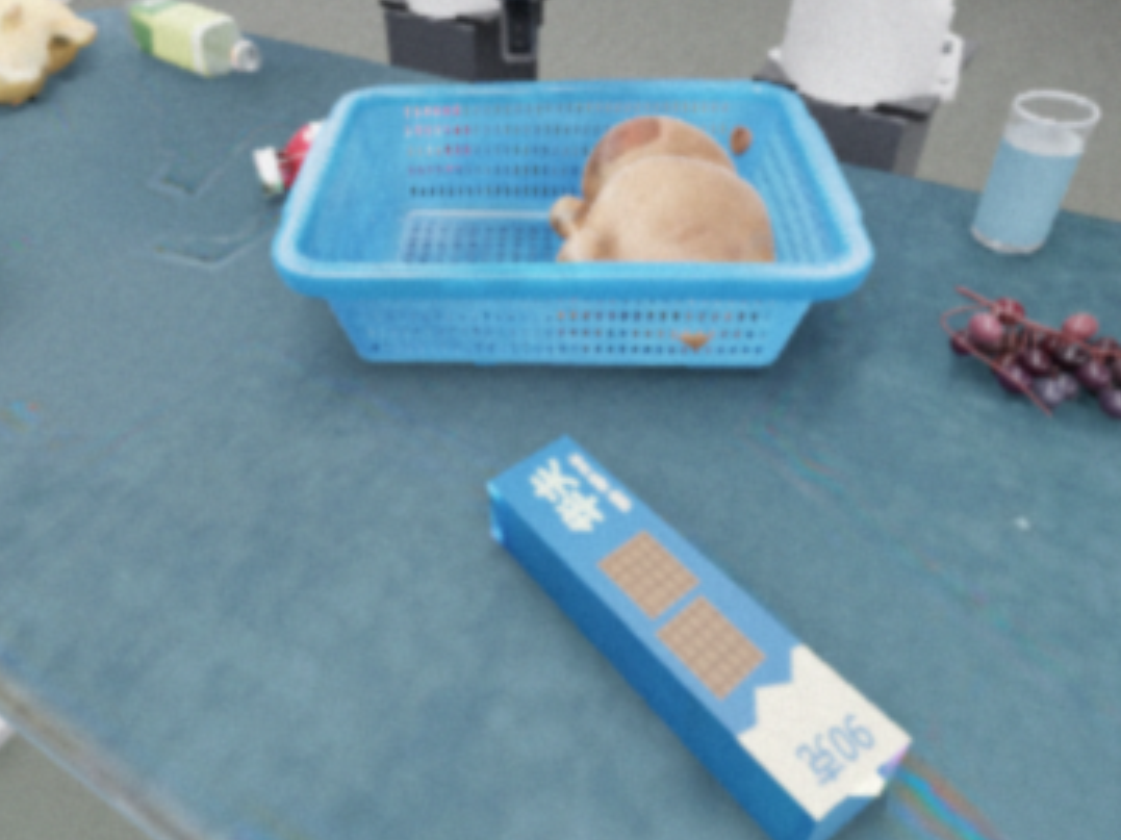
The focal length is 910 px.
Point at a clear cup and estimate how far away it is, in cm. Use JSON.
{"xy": [1028, 185], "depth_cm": 63.9}
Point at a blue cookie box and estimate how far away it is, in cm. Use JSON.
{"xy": [669, 641], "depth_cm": 39.1}
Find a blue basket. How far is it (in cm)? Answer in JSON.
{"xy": [819, 245], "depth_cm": 54.7}
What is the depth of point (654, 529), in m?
0.438
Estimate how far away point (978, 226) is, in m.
0.684
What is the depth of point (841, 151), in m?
0.898
